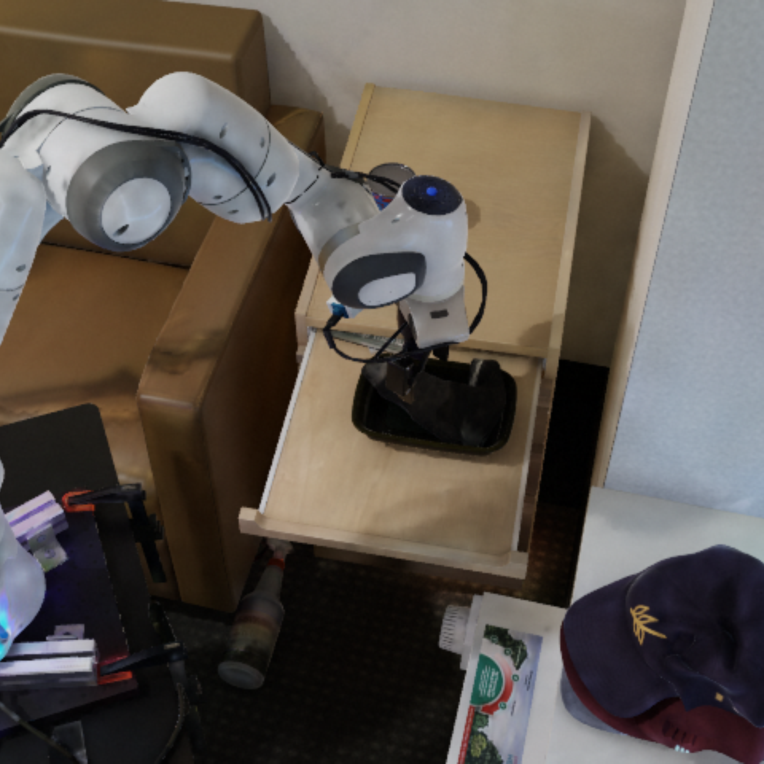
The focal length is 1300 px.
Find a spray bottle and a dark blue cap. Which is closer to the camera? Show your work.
Spray bottle: at (252, 627), depth ≈ 233.6 cm
Dark blue cap: at (632, 627), depth ≈ 142.7 cm
Depths: 142.7 < 233.6
Answer: dark blue cap
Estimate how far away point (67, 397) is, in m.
2.190
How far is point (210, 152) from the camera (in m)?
1.244
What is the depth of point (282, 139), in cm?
132.5
